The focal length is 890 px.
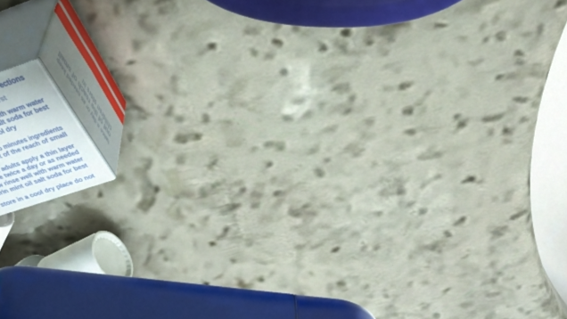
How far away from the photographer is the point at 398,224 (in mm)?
249

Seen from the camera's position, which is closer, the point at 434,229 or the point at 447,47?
the point at 447,47

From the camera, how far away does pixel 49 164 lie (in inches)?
7.65

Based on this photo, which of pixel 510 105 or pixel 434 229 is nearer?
pixel 510 105

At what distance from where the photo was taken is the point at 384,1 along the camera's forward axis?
0.470ft

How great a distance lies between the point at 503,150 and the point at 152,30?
0.316 ft

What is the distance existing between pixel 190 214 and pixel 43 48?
3.02 inches

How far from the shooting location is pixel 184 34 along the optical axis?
0.210 meters

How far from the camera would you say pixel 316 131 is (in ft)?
0.750

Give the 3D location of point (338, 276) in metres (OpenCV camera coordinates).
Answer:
(0.016, 0.034, 0.260)

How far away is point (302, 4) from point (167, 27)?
2.88 inches

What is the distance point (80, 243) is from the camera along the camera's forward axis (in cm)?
23.2

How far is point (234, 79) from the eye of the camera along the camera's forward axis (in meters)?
0.218

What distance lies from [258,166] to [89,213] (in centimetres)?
4.9

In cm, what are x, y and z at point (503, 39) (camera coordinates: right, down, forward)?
(5.3, -2.9, 21.5)

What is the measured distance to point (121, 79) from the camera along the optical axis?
0.217m

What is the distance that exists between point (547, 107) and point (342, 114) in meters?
0.127

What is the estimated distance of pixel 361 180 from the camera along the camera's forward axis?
239mm

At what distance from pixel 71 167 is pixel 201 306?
9.7cm

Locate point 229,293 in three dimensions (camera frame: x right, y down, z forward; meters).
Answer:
(-0.007, 0.017, 0.109)
